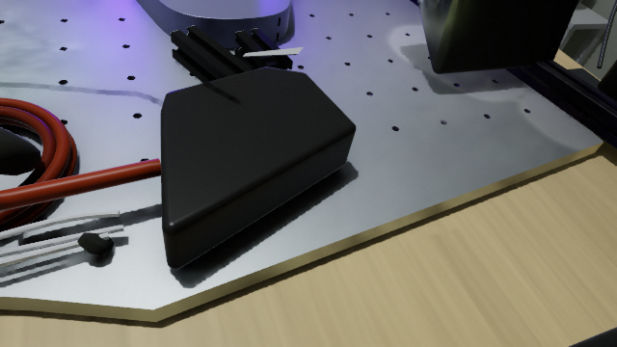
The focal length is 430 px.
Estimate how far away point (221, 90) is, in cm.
23.3
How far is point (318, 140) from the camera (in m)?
0.217
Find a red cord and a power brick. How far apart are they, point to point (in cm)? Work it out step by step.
Red cord: pixel (19, 201), depth ≈ 17.3 cm
Power brick: pixel (248, 174), depth ≈ 19.2 cm
Difference across the image ≈ 9.1 cm
Depth difference = 19.2 − 17.3 = 1.9 cm
Straight-line distance = √(difference across the image² + depth difference²) = √(9.1² + 1.9²) = 9.3 cm
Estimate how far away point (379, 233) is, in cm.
23.4
